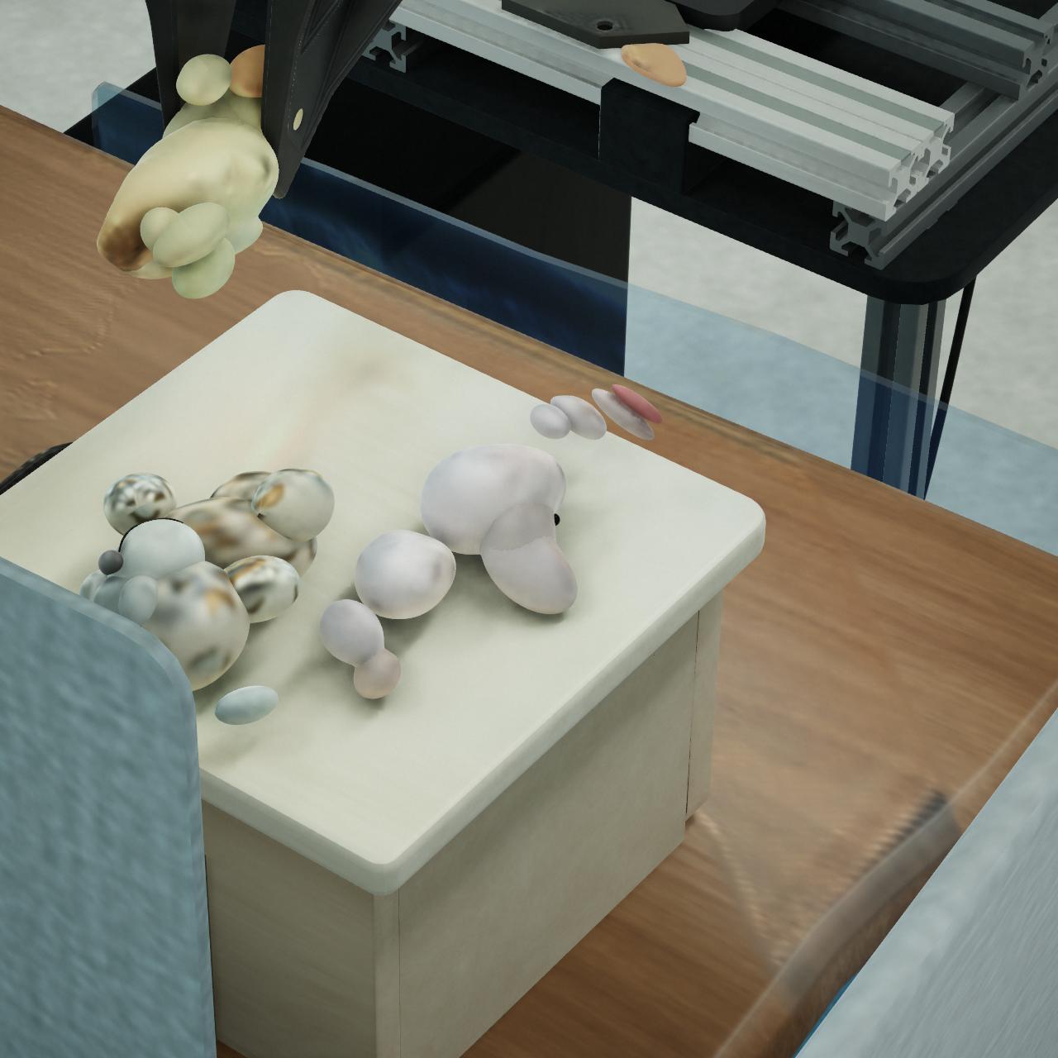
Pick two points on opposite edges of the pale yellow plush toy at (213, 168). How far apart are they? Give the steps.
Real span ≈ 2.9 cm
Opposite edges: (160, 140), (270, 198)
Span in pixels = √((270 - 160)² + (198 - 140)²) = 124 px
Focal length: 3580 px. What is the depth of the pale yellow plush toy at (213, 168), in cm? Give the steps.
Depth = focal length × real span / span in pixels = 3580 × 2.9 / 124 = 83.7 cm
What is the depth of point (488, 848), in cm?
80.7
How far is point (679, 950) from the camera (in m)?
0.87
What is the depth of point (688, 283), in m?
2.19
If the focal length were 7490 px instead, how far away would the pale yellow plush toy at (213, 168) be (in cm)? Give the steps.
Depth = focal length × real span / span in pixels = 7490 × 2.9 / 124 = 175.2 cm
